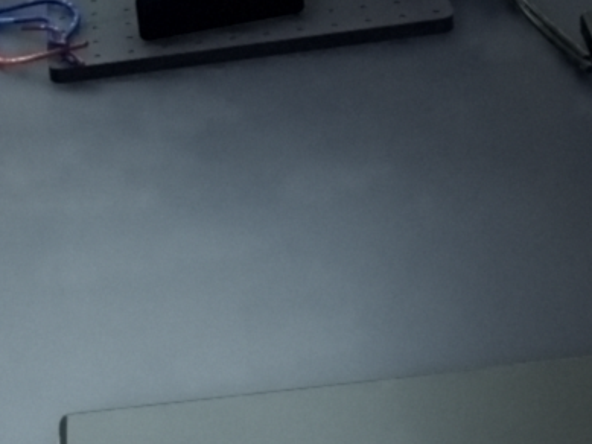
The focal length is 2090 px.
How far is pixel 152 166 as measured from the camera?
1.418 metres

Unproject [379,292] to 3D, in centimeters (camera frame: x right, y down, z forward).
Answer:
(5.0, 4.2, 125.7)

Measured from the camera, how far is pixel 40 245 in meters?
1.340

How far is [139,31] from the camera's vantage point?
1.551 m

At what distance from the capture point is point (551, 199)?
4.375 feet

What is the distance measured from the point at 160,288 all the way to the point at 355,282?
120 millimetres

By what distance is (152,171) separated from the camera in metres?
1.412

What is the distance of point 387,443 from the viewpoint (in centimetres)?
109.7

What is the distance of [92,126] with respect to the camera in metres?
1.476

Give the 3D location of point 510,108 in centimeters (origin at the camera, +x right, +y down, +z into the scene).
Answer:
(14.7, -7.8, 144.4)

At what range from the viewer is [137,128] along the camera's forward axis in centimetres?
146.8

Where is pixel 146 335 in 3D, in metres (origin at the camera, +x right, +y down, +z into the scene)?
(-0.089, 0.067, 1.239)

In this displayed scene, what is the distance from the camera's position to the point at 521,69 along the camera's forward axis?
58.82 inches

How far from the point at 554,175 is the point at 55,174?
0.337 m
